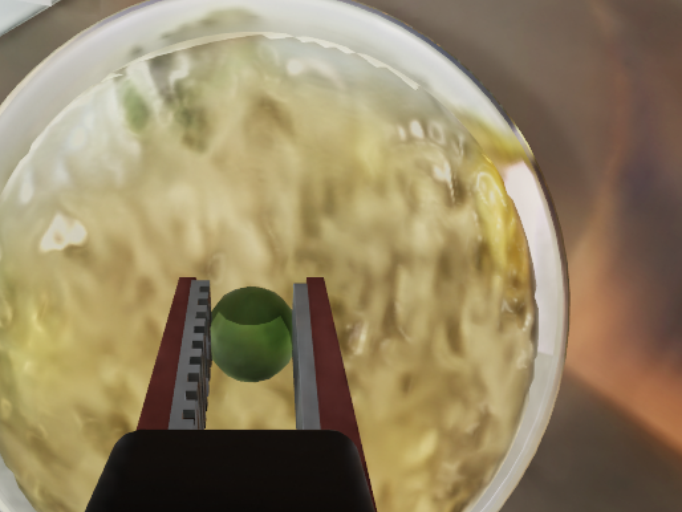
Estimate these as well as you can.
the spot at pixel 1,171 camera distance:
21.4cm.
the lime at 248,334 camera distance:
13.8cm.
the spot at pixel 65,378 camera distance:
18.7cm.
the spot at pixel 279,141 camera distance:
19.6cm.
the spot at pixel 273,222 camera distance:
18.8cm.
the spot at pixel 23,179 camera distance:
19.8cm.
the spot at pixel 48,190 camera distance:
19.4cm.
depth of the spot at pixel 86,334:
18.6cm.
